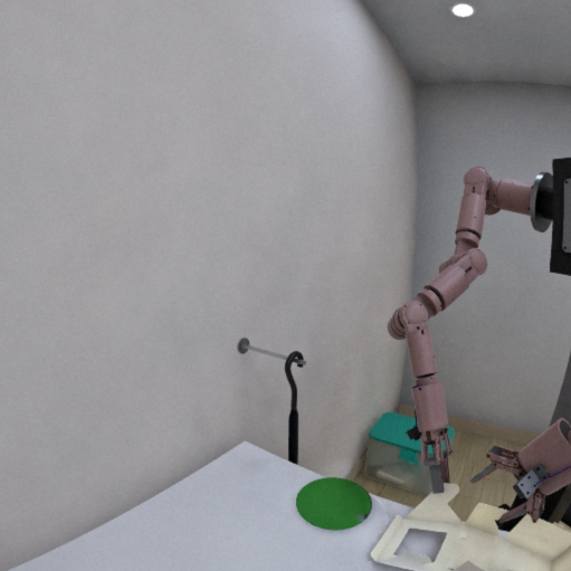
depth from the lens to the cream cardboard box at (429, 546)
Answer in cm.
Around 39.1 centimeters.
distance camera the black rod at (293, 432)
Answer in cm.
Around 71.4 centimeters.
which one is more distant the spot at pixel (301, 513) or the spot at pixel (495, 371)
The spot at pixel (495, 371).
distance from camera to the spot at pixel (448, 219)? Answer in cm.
Around 204.0 centimeters.
